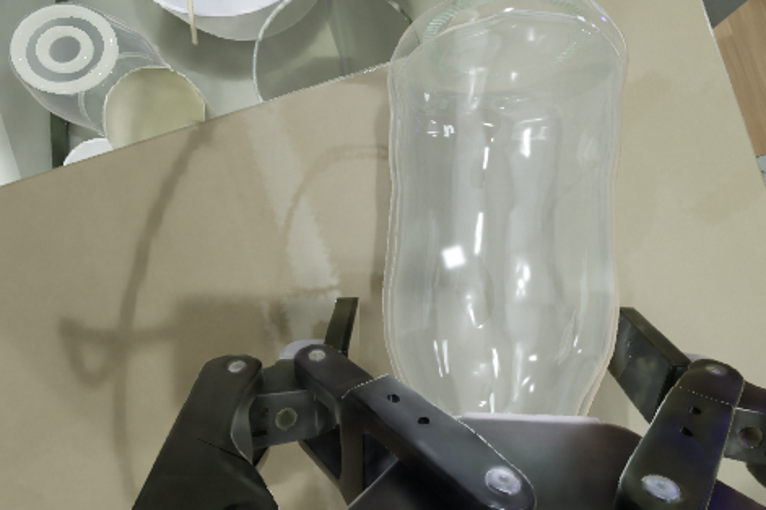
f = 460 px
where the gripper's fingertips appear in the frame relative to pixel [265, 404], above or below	above
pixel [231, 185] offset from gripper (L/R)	10cm to the left
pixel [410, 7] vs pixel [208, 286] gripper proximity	pixel [208, 286]
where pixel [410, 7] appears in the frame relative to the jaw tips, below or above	above
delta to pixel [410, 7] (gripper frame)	2cm to the left; 13cm up; 20cm forward
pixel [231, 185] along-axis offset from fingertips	3cm
